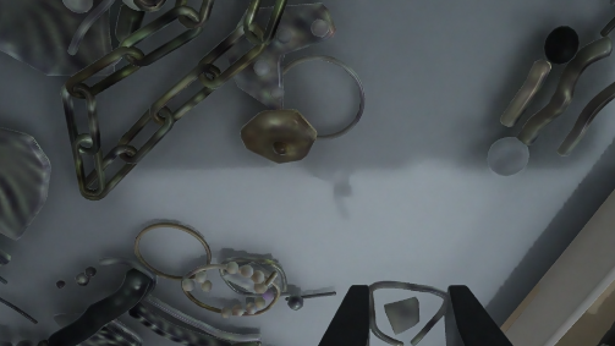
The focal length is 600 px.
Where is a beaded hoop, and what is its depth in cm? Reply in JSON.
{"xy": [225, 313], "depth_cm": 19.1}
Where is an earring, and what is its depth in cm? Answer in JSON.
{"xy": [418, 287], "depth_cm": 12.8}
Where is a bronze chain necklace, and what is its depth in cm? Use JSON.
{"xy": [207, 65], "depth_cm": 13.8}
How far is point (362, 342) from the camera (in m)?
0.113
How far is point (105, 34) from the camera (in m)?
0.135
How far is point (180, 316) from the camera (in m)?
0.195
